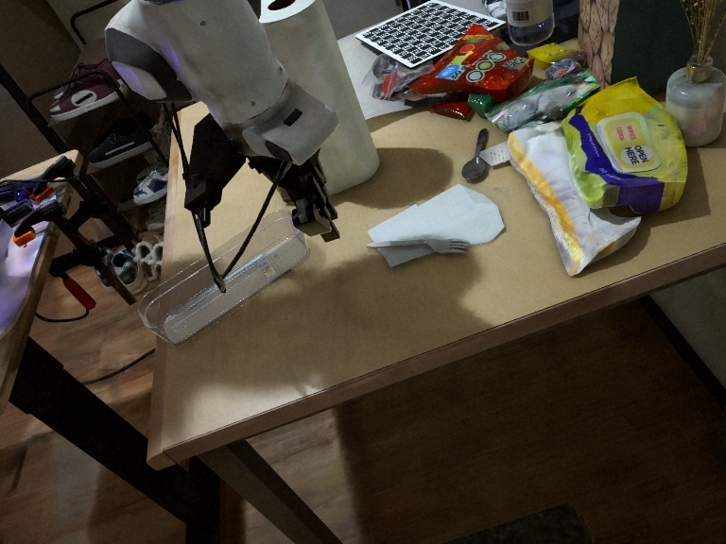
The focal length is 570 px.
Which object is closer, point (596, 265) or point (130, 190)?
point (596, 265)

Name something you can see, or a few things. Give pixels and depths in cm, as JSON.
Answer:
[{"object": "clear plastic case", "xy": [287, 255], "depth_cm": 80.3}, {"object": "white napkin", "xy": [426, 221], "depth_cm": 80.9}]

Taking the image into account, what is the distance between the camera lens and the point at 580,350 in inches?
57.31

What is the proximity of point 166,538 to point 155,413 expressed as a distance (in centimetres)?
90.9

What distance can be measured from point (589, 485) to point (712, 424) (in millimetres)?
300

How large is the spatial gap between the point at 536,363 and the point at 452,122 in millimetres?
765

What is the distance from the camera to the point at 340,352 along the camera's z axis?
0.699 meters

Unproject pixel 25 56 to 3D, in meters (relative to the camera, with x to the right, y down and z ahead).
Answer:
(-1.231, -0.787, 2.083)

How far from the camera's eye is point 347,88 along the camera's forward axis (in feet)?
2.712

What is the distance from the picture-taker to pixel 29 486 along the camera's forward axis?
1.697m

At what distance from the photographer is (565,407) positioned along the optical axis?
1367 millimetres

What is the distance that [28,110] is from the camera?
200.4cm

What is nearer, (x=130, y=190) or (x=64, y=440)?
(x=64, y=440)

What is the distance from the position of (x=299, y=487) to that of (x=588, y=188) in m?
1.072

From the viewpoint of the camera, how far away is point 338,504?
4.507ft

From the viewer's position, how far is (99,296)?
2235 mm

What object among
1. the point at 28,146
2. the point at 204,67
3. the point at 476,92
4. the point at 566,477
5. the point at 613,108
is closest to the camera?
the point at 204,67

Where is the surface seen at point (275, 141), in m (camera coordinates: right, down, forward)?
(-0.084, -0.126, 0.548)
